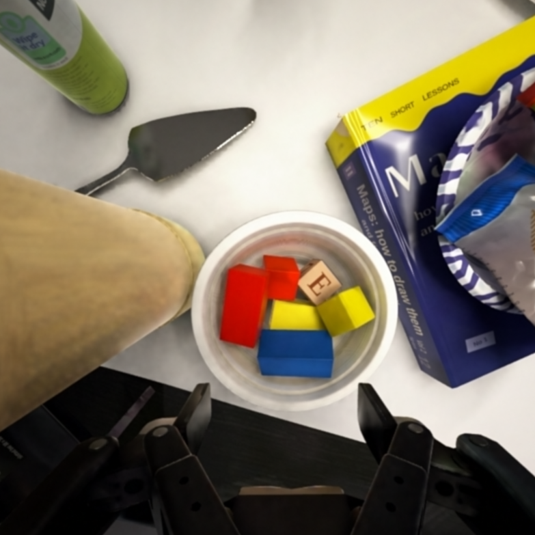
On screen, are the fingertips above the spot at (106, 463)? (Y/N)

Y.

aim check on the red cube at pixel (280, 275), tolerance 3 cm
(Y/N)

N.

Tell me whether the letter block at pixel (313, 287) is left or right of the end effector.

right

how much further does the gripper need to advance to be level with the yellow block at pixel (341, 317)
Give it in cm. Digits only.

5.4

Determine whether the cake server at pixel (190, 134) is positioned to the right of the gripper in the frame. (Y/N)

N.

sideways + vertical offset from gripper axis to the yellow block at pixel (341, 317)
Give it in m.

right: 0.044, up: 0.030

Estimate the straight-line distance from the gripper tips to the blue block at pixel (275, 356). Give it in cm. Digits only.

5.4

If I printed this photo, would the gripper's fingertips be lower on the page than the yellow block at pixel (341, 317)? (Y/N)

Y.

